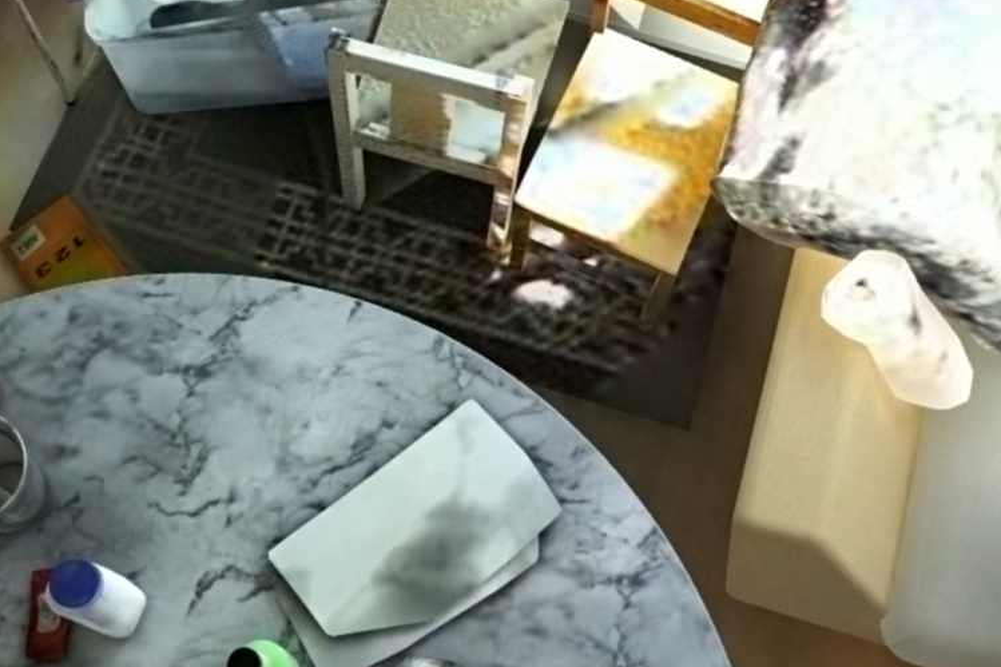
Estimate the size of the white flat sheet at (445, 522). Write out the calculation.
True size ~ 25.6 cm
Edges: (298, 635), (530, 459)
Size in pixels = sqrt((530 - 298)**2 + (635 - 459)**2) = 291 px
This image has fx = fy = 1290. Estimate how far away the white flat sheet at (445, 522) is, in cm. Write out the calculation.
Depth = focal length * true size / size in pixels = 1290 * 25.6 / 291 = 113.5 cm
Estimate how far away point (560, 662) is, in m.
1.125
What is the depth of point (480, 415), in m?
1.196
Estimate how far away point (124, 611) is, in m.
1.045
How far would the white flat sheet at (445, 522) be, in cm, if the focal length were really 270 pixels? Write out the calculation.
Depth = focal length * true size / size in pixels = 270 * 25.6 / 291 = 23.8 cm
